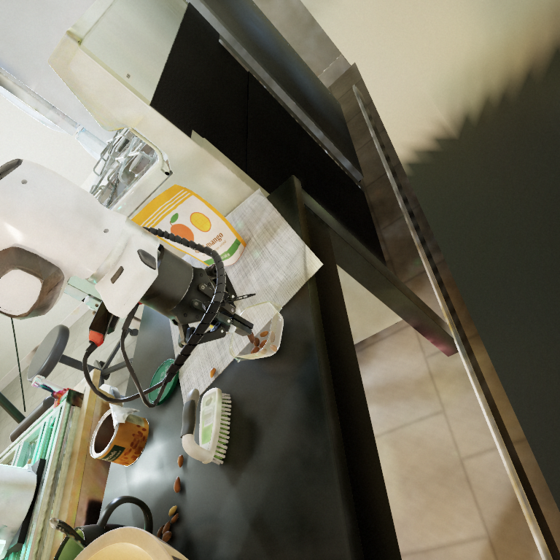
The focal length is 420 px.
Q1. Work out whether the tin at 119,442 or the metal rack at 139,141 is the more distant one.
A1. The metal rack

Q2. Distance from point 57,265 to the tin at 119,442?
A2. 37.9 cm

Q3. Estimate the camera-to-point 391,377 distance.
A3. 133.5 cm

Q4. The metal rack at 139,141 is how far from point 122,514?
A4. 85.0 cm

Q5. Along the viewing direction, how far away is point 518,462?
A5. 96.1 cm

